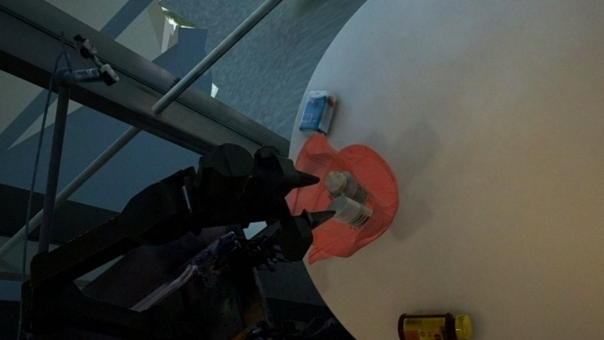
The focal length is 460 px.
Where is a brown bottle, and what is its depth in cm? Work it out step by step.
Location: (444, 334)
Endpoints: (398, 329), (455, 329)
Span in the image = 455 − 398 = 57 px
Actual span ≈ 9.0 cm
Distance from the camera = focal length × actual span ÷ span in the image = 460 × 9.0 ÷ 57 = 72.6 cm
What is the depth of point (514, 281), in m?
0.719
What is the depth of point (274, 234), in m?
1.058
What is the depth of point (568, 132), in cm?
74.8
